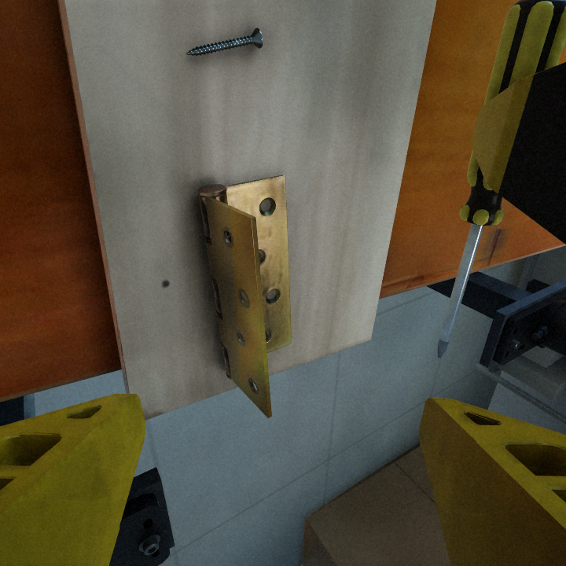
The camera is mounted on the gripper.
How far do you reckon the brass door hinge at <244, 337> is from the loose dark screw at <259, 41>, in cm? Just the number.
12.1

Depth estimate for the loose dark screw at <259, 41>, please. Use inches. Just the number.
5.8

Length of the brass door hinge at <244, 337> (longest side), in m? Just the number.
0.111

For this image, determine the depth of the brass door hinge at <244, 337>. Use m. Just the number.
0.172

